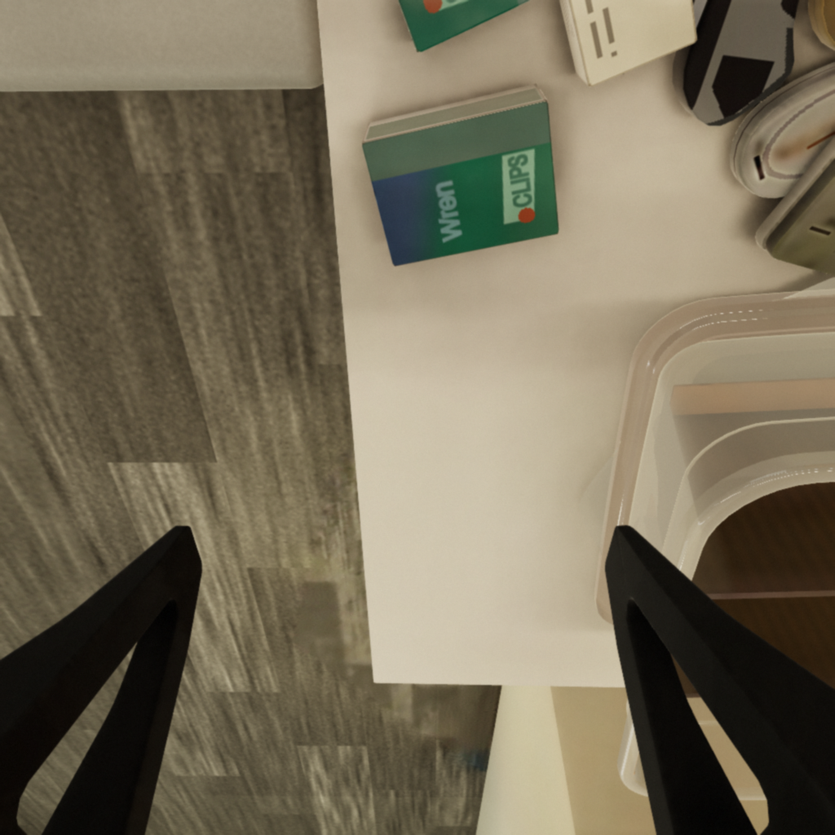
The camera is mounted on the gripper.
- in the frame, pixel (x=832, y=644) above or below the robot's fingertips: below
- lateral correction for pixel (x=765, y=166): right
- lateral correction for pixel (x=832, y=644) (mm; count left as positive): -220
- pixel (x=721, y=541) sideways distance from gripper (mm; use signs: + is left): -140
